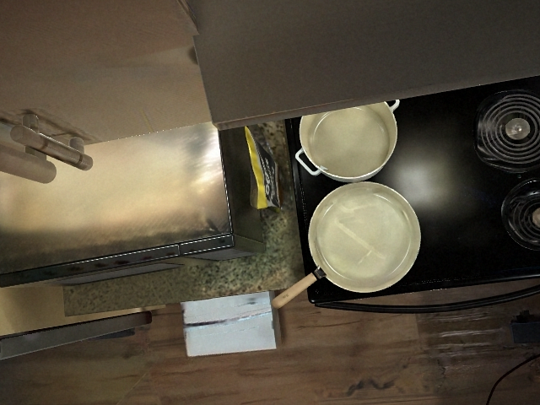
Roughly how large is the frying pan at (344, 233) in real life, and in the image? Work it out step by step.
Real span ≈ 28.9 cm
Edges: (308, 237), (421, 237)
Span in the image = 421 − 308 = 113 px
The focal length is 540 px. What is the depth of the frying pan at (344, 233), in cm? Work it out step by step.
Depth = focal length × real span / span in the image = 540 × 28.9 / 113 = 138.1 cm
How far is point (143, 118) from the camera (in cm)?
97.9
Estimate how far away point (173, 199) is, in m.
1.293
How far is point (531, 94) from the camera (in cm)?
142.4
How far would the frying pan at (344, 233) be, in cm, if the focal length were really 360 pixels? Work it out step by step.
Depth = focal length × real span / span in the image = 360 × 28.9 / 113 = 92.1 cm
